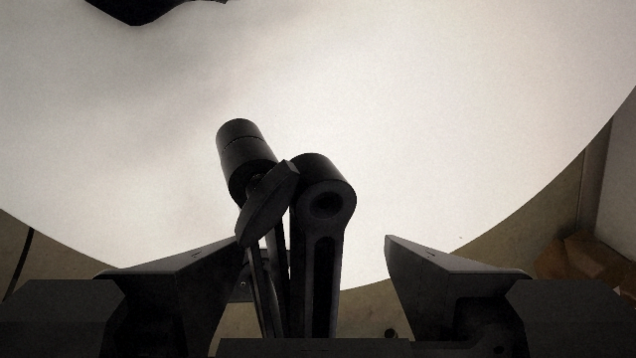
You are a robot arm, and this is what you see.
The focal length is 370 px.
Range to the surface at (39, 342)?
It's about 9.6cm away.
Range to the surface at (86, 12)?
It's about 29.0cm away.
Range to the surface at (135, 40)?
It's about 30.9cm away.
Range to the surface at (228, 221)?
It's about 42.3cm away.
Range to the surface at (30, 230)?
It's about 48.6cm away.
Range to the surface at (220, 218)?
It's about 41.7cm away.
